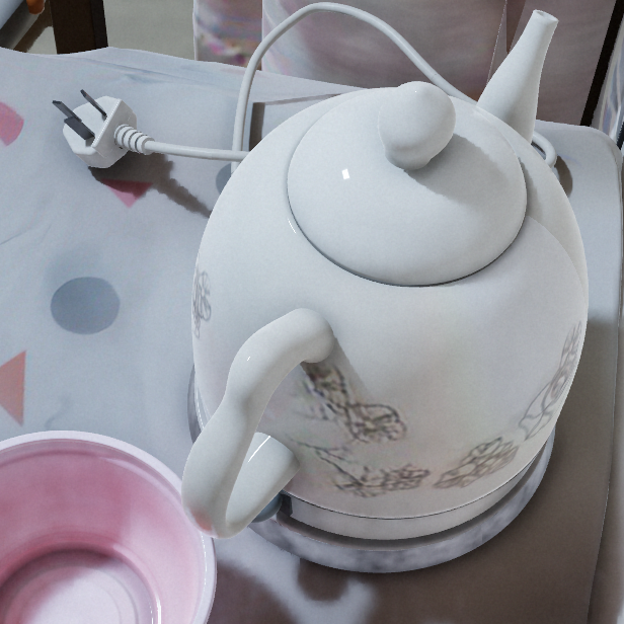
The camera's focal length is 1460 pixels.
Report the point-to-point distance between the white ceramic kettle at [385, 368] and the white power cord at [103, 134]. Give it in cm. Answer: Approx. 24.5 centimeters.
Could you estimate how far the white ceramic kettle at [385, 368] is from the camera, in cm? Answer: Approx. 49.7 centimeters.
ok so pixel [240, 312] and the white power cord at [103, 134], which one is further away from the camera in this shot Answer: The white power cord at [103, 134].
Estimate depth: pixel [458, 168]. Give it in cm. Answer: Approx. 49.3 centimeters.
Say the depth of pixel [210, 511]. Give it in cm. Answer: Approx. 48.6 centimeters.
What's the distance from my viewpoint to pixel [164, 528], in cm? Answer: Approx. 57.2 centimeters.
